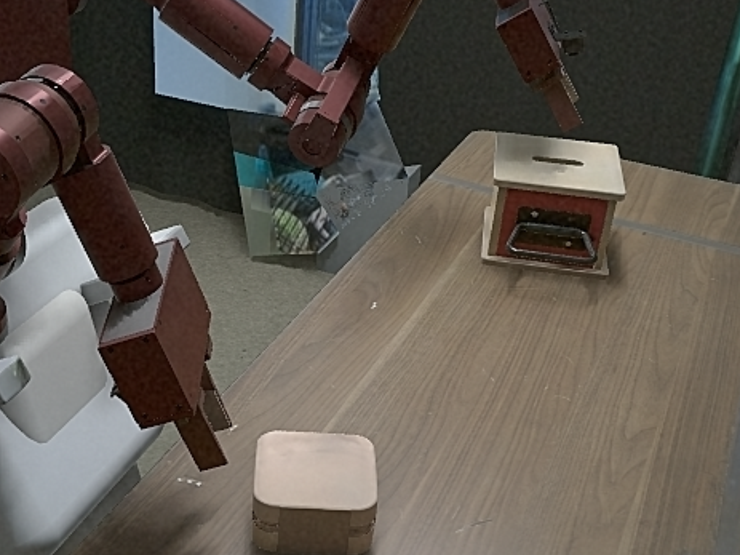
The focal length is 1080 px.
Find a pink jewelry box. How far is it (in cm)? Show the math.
Position in the image: (315, 483)
Edges: (252, 490), (376, 496)
Apparent span = sqrt((376 - 252)^2 + (496 - 490)^2) = 124 px
True span ≈ 9.8 cm
Depth = focal length * true span / apparent span = 1080 * 9.8 / 124 = 85.4 cm
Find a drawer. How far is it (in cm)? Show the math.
Position in the image: (566, 232)
Edges: (501, 221), (600, 234)
Apparent span = sqrt((600 - 501)^2 + (234 - 221)^2) = 100 px
True span ≈ 11.4 cm
Depth = focal length * true span / apparent span = 1080 * 11.4 / 100 = 123.1 cm
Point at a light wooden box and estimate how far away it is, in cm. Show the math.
Position in the image: (534, 165)
Edges: (492, 197), (613, 213)
Apparent span = sqrt((613 - 492)^2 + (213 - 197)^2) = 122 px
True span ≈ 13.9 cm
Depth = focal length * true span / apparent span = 1080 * 13.9 / 122 = 123.0 cm
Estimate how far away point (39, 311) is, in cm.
121.7
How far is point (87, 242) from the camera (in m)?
0.746
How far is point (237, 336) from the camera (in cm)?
275.8
